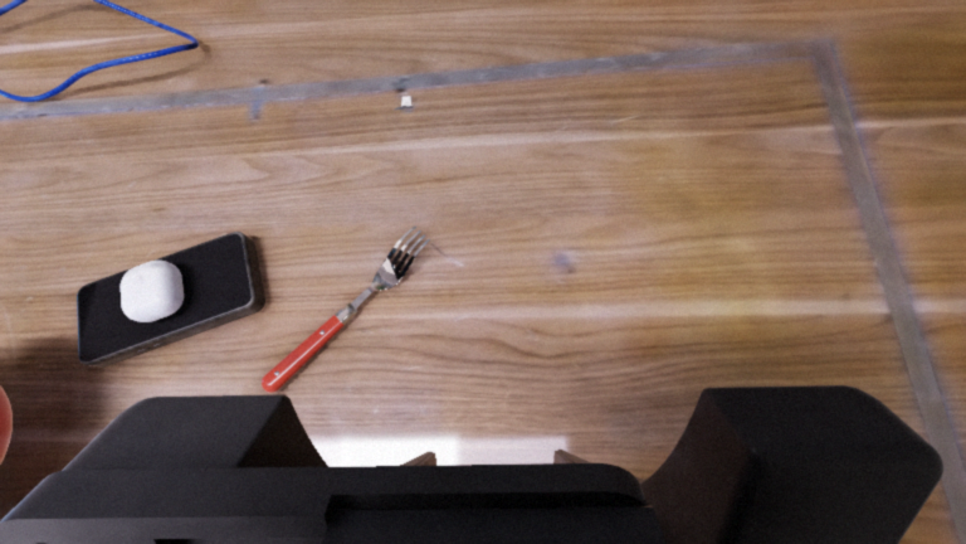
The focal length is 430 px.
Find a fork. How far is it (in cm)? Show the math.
Pixel: (274, 378)
Edge pixels: (268, 392), (425, 234)
Size in the image = sqrt((425 - 268)^2 + (392 - 234)^2) = 223 px
Real size: about 18.9 cm
Depth = focal length * real size / size in the image = 430 * 18.9 / 223 = 36.4 cm
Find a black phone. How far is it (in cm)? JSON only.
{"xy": [219, 266], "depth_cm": 39.8}
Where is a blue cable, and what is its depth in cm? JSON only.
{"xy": [74, 79], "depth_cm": 48.1}
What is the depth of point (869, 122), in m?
0.402
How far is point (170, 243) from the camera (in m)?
0.433
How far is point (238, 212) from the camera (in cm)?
43.6
